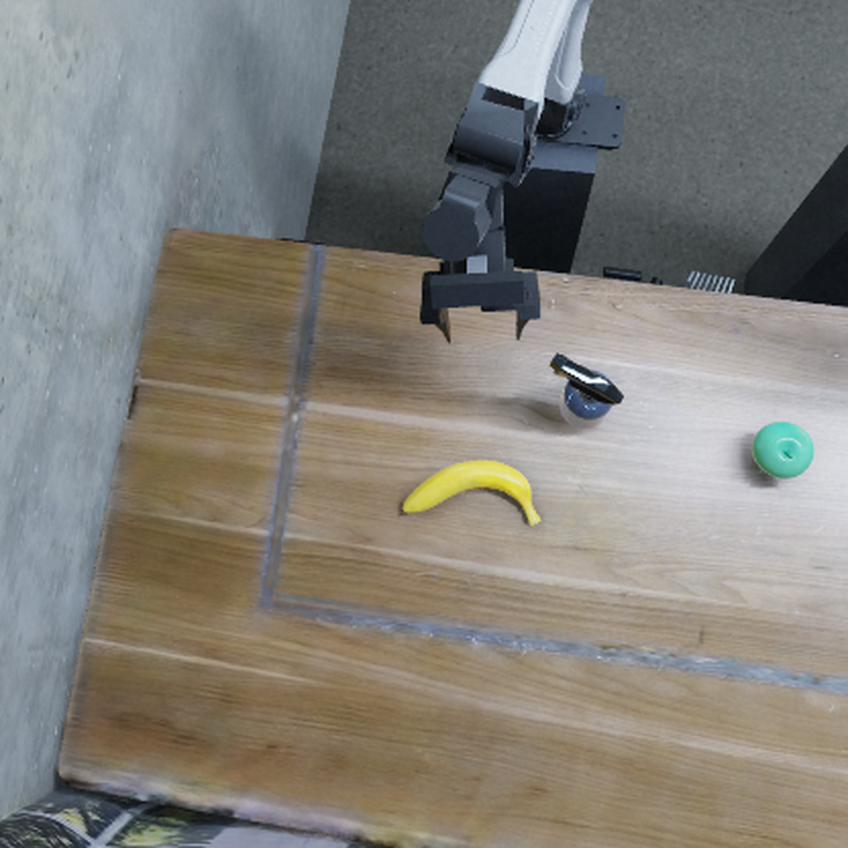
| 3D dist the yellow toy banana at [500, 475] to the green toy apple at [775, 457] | 0.33 meters |
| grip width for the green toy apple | 0.07 meters |
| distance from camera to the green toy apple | 1.45 meters |
